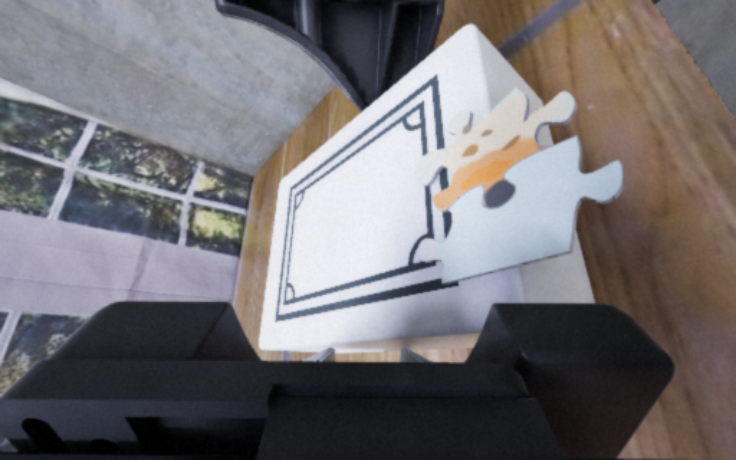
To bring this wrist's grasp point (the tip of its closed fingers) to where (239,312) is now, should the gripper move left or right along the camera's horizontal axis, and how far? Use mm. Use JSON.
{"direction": "left", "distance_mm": 254}

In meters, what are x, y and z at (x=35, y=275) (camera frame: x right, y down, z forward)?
(-0.528, 0.072, 0.522)

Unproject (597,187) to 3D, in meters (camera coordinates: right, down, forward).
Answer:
(0.053, -0.010, 0.076)

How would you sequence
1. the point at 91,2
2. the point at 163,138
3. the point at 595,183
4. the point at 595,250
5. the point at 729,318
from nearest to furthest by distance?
1. the point at 595,183
2. the point at 729,318
3. the point at 595,250
4. the point at 91,2
5. the point at 163,138

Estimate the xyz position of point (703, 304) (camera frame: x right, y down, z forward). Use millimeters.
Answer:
(170, 38, 167)

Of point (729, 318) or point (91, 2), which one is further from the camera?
point (91, 2)

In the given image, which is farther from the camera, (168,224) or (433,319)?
(168,224)

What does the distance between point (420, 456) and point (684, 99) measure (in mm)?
267

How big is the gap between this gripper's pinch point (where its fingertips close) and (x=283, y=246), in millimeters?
86

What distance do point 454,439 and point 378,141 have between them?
13.6 centimetres

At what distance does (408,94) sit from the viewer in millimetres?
145

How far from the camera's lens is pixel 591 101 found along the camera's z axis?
23.9 cm

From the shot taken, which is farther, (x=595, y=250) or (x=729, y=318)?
(x=595, y=250)

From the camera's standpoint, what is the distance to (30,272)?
1.706 ft

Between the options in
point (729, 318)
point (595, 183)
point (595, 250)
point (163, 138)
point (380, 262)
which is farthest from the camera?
point (163, 138)

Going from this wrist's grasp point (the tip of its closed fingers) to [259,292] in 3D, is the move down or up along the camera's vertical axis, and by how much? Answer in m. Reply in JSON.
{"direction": "down", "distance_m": 0.056}

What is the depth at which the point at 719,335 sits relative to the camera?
16.0 cm

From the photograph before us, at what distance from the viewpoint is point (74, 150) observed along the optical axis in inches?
24.90

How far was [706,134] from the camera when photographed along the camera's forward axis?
184mm

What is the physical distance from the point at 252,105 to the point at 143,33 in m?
0.195

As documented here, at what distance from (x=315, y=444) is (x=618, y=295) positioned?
0.224 meters

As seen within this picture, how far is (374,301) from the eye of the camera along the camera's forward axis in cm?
12.7

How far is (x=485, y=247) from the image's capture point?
9.3 cm

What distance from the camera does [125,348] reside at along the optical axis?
0.136ft

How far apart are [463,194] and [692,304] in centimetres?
16.0

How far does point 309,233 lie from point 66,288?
59.2cm

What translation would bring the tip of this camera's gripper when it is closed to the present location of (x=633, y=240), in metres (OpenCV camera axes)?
(0.159, -0.052, 0.042)
